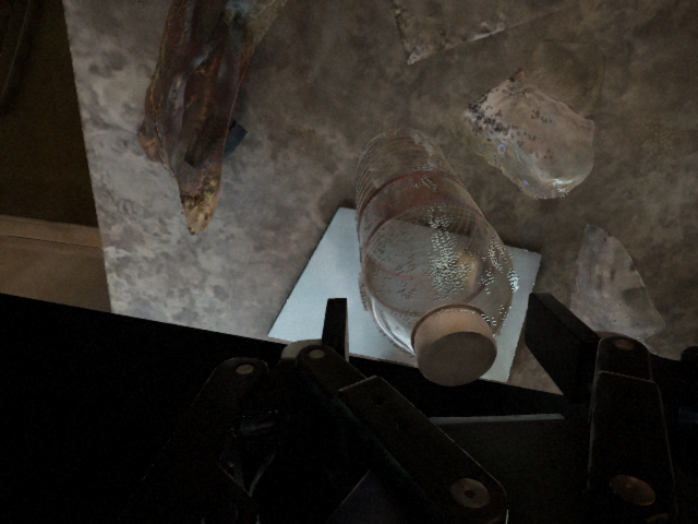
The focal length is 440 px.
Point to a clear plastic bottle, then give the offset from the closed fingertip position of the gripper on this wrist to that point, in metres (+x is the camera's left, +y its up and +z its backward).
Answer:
[452,251], offset (-0.005, 0.024, 0.008)

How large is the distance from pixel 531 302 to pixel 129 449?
17.7cm

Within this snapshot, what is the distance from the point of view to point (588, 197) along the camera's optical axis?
1.095 feet

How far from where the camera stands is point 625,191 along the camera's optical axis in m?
0.331

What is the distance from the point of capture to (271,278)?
0.372m

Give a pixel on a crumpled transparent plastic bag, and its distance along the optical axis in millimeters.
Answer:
[218, 43], 246 millimeters

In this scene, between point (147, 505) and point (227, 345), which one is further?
point (227, 345)

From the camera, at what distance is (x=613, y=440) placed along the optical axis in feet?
0.261

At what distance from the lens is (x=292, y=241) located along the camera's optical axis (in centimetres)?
35.3

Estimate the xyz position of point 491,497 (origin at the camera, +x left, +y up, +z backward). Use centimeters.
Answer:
(-2.2, -3.7, -6.9)

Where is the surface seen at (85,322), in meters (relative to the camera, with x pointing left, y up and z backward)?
(0.151, -0.035, -0.251)

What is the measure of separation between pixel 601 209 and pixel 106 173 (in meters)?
0.375

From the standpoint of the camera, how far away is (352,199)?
0.334m

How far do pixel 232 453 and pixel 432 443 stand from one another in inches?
1.70

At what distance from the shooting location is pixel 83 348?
23.4cm

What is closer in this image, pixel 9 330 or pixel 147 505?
pixel 147 505

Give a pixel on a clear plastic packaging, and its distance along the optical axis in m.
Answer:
[560, 104], 0.254 m

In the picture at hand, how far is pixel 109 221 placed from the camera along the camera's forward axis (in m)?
0.343

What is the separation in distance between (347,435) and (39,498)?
0.144 m

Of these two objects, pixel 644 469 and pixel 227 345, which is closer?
pixel 644 469
